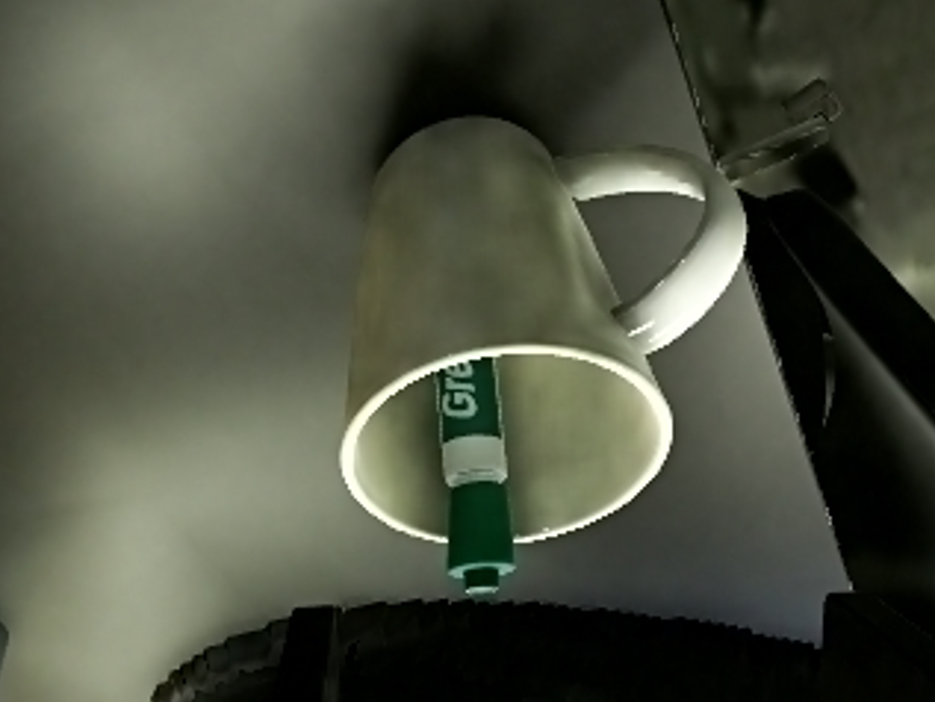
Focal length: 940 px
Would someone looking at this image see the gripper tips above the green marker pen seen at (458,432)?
no
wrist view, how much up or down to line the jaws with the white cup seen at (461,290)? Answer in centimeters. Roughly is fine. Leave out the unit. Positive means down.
-5
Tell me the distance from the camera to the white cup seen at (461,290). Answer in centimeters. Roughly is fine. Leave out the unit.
22
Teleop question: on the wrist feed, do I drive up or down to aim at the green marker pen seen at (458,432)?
up
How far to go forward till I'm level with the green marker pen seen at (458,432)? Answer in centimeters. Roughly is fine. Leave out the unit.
10
